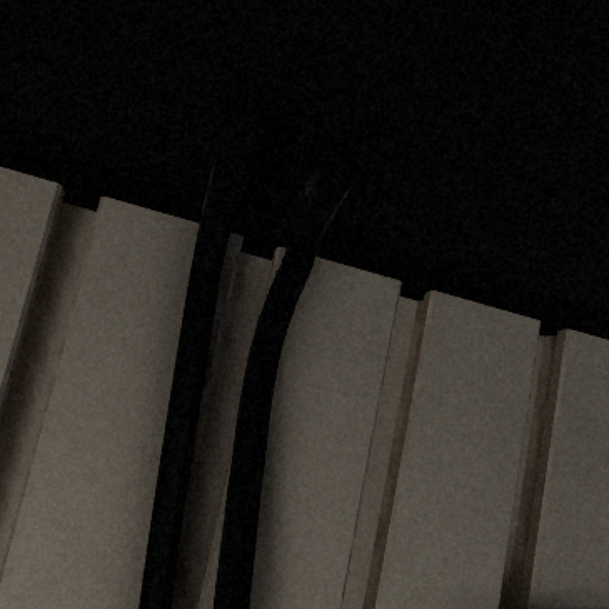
pixel (274, 135) observed depth: 122 mm
pixel (269, 104) observed depth: 111 mm
pixel (119, 110) observed depth: 125 mm
pixel (528, 44) observed depth: 84 mm
